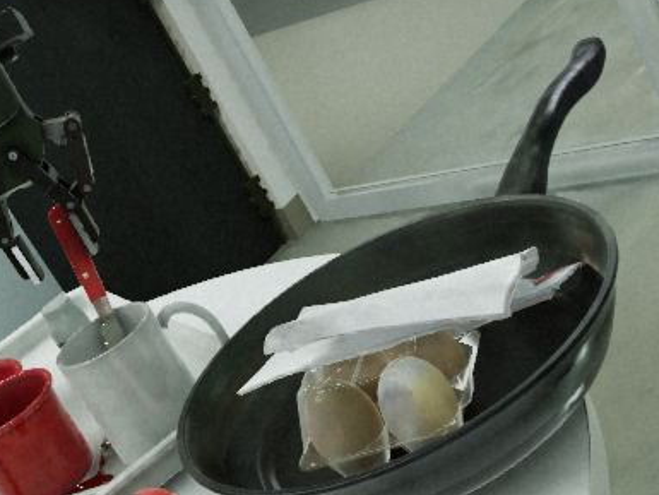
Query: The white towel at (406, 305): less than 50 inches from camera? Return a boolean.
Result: true
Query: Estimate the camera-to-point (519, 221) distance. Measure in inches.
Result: approximately 35.5 inches
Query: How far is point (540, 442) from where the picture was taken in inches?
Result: approximately 28.3 inches
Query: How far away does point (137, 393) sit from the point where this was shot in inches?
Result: approximately 36.0 inches
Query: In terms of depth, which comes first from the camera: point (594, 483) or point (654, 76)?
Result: point (594, 483)
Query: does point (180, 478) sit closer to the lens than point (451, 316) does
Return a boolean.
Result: false
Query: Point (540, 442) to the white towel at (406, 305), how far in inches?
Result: approximately 4.3 inches
